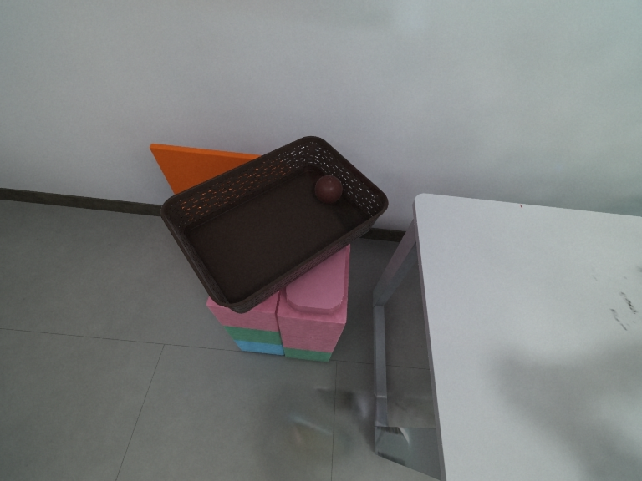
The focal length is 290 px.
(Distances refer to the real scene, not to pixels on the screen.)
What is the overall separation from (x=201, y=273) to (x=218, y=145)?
576mm

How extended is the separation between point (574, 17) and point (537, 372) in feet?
2.343

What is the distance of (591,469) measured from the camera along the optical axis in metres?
0.445

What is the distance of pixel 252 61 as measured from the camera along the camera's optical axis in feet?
2.396

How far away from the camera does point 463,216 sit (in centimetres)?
69.8

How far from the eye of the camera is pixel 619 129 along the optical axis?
79.9 cm

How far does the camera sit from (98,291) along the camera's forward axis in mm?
1134

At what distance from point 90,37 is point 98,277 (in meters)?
0.850

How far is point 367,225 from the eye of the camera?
0.668m

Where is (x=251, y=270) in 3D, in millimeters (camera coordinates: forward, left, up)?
(657, 158, -69)

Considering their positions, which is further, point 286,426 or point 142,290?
point 142,290

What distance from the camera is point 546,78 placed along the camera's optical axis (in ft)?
2.309

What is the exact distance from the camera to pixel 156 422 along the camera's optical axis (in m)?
0.921

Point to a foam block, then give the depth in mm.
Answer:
(323, 298), 636 mm

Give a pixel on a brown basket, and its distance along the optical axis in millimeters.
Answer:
[262, 256], 678 millimeters

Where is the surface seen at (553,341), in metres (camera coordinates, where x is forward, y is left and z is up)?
(0.549, -0.439, -0.190)

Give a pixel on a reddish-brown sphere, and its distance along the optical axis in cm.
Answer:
(329, 190), 72.5 cm

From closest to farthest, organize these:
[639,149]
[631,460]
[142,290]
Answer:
[631,460] → [639,149] → [142,290]

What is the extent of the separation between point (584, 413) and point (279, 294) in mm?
600

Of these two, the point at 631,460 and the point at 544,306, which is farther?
the point at 544,306
